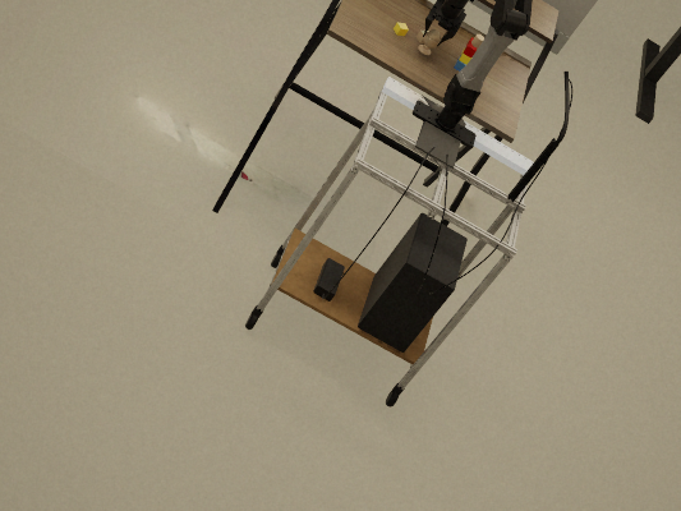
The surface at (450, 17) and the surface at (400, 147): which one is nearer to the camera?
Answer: The surface at (450, 17)
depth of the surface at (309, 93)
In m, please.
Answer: 5.03 metres
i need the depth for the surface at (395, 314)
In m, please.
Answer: 4.20 metres
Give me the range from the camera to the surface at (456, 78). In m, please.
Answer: 4.10 metres
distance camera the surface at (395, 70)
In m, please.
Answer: 4.24 metres
